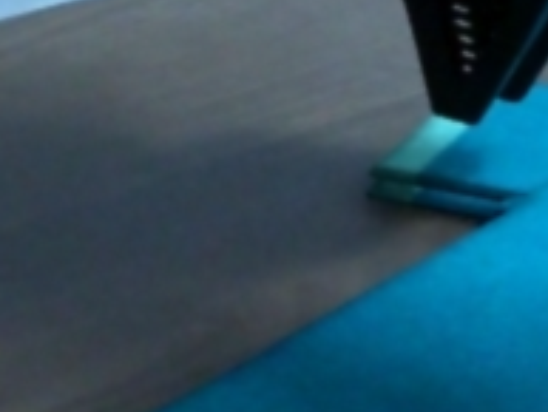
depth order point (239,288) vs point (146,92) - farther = point (146,92)
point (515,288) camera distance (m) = 0.834
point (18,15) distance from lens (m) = 1.109
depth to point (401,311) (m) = 0.816
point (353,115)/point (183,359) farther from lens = point (353,115)
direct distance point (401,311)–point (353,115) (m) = 0.200
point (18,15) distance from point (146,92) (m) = 0.103
